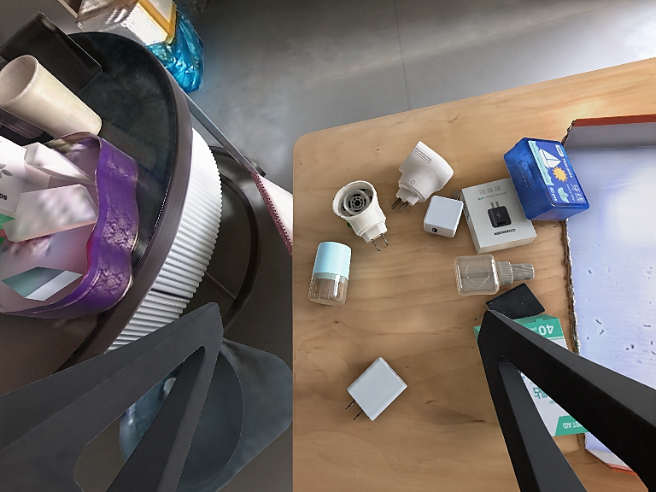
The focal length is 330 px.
For pixel 5,297 versus the small white usb charger near 444,224, closer to the camera is the small white usb charger near 444,224.
For the clear bottle near 488,276 versus the white round plug near 362,202, closer to the camera is the clear bottle.
For pixel 225,419 versus the blue box near 553,175, closer to the camera is the blue box near 553,175.
The distance of the clear bottle near 488,276 from the white round plug near 362,202 is about 0.160 meters.
Going straight from the small white usb charger near 444,224 to pixel 618,349 covers 0.197 meters.
The camera depth at the clear container near 335,256 is 0.379 meters.
Checking the white charger box near 494,202 against pixel 161,395, the one with less depth is the white charger box near 494,202.
